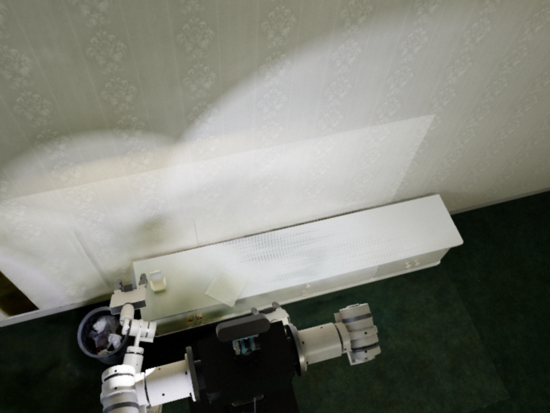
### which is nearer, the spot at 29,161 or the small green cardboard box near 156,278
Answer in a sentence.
That's the spot at 29,161.

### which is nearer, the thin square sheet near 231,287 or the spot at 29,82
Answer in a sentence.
That's the spot at 29,82.

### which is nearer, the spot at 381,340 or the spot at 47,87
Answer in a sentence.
That's the spot at 47,87.

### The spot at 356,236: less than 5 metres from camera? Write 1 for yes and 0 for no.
1

